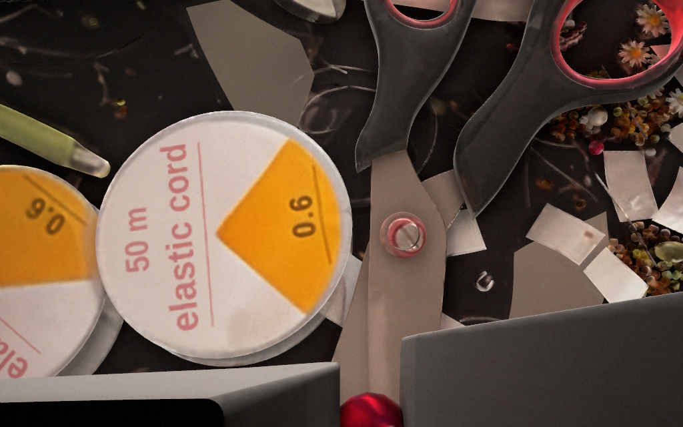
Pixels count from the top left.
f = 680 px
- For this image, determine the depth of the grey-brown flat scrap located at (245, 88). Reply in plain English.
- The range from the camera to the grey-brown flat scrap located at (245, 88) is 19.7 cm.
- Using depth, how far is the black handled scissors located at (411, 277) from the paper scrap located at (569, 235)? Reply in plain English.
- A straight line from the black handled scissors located at (411, 277) to the paper scrap located at (569, 235) would be 4.4 cm long.
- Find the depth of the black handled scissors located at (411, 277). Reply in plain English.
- The camera's distance to the black handled scissors located at (411, 277) comes out to 16.8 cm.
